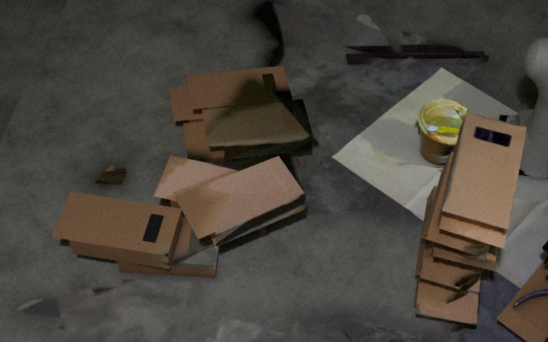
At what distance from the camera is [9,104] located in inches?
80.22

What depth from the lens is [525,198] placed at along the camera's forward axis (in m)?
1.884

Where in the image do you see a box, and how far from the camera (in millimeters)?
[99,215], 1668 millimeters

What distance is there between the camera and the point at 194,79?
6.408ft

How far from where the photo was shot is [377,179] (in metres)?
1.910

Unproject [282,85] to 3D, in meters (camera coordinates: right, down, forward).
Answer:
(0.022, -0.232, 1.952)

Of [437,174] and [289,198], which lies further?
[437,174]

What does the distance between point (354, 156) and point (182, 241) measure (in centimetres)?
54.2

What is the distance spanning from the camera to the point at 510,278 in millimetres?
1734

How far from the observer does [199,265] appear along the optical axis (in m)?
1.668

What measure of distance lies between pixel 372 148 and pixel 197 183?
1.711 feet

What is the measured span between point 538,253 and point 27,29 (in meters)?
1.615

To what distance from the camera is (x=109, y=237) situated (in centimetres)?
163.3

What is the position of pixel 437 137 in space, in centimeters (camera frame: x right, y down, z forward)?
(41.7, -8.6, 183.8)

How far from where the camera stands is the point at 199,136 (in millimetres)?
1905

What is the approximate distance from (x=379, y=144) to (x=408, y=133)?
9.2cm

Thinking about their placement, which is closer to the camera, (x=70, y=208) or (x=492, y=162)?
(x=492, y=162)

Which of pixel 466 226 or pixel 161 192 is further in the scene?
pixel 161 192
